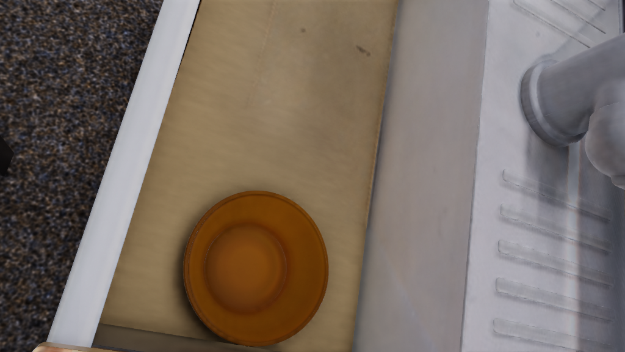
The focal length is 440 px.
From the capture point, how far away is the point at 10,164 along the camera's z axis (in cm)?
59.0

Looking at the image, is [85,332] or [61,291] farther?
[61,291]

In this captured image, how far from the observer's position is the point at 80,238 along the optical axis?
607 millimetres

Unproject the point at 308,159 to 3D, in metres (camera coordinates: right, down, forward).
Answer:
(-0.003, -0.011, 0.286)

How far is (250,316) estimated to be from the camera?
0.241m

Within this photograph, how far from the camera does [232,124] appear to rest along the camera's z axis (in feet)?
0.878

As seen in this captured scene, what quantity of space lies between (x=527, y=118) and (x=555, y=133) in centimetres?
1.7

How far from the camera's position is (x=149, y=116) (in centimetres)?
16.9

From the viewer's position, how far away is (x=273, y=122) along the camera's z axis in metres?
0.280

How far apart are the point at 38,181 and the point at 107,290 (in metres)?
0.542

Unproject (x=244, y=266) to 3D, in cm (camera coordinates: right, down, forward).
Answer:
(-3.9, 5.1, 25.0)

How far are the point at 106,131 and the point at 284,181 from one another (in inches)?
18.69

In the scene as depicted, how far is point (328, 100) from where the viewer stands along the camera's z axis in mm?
302

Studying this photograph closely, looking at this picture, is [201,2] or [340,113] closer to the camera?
[201,2]

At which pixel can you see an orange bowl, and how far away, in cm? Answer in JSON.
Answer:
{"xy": [238, 292], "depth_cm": 24.5}

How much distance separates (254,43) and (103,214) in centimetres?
16.7

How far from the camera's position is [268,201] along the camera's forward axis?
24.4cm

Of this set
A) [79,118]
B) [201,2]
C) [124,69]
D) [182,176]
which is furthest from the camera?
[124,69]
